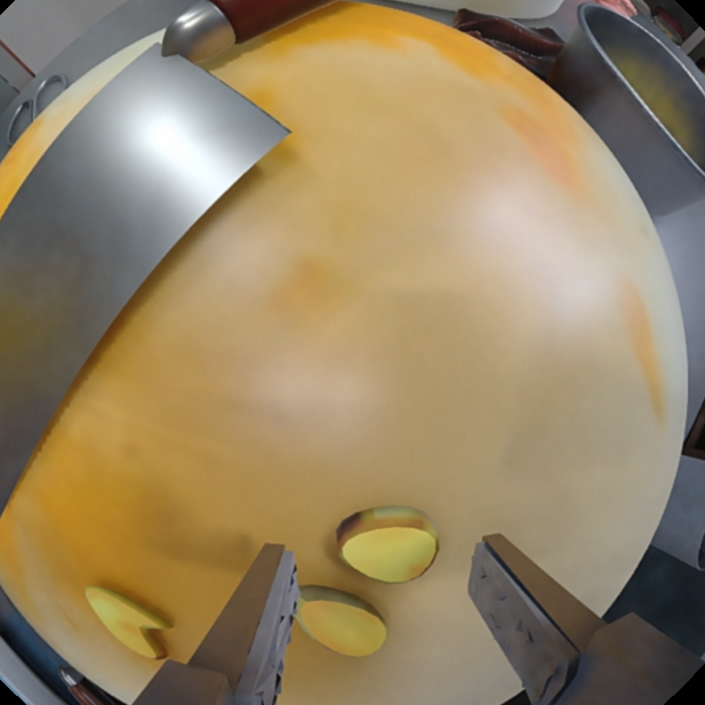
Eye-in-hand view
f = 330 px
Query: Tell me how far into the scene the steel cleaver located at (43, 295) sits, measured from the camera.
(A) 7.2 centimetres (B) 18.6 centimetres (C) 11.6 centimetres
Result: A
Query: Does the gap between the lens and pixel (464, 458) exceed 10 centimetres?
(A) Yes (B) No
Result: B
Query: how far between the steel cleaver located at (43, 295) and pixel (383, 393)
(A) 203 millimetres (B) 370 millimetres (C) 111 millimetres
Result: C
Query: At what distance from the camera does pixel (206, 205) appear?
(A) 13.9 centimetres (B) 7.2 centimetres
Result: B
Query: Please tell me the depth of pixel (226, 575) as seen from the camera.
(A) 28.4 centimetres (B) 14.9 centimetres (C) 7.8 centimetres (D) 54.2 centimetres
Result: C
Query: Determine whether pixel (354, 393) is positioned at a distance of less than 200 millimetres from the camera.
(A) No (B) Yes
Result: B
